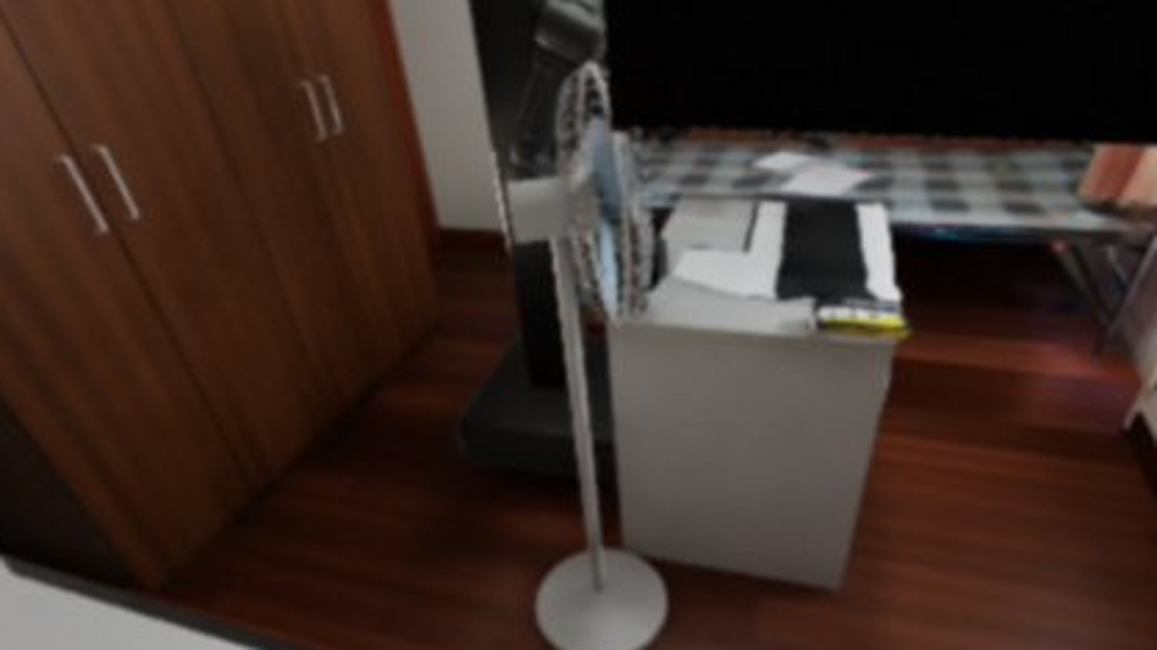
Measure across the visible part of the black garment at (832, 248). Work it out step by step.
True size: about 19.9 cm
Edges: (780, 248), (862, 248)
Size in the image = 862 - 780 = 82 px
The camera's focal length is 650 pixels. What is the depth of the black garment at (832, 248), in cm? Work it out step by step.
Distance = focal length * true size / size in the image = 650 * 19.9 / 82 = 157.7 cm
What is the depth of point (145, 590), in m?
1.738
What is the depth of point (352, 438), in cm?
234.8
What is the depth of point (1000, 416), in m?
2.174
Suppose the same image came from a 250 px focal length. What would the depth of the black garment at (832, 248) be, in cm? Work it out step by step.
Distance = focal length * true size / size in the image = 250 * 19.9 / 82 = 60.7 cm
